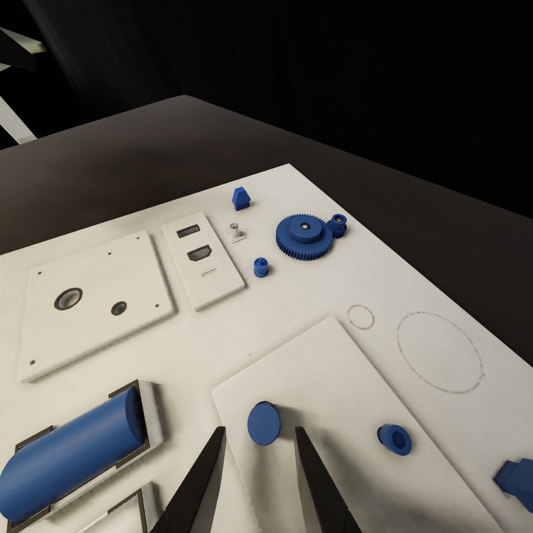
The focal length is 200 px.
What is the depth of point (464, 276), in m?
0.21
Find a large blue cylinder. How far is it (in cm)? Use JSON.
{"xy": [50, 459], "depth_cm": 10.0}
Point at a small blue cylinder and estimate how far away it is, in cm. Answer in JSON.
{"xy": [264, 416], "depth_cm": 9.7}
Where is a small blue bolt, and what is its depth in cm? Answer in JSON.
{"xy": [396, 443], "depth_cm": 11.0}
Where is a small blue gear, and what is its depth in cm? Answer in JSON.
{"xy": [337, 226], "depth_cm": 21.6}
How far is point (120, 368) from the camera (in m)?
0.15
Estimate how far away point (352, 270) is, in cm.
20.3
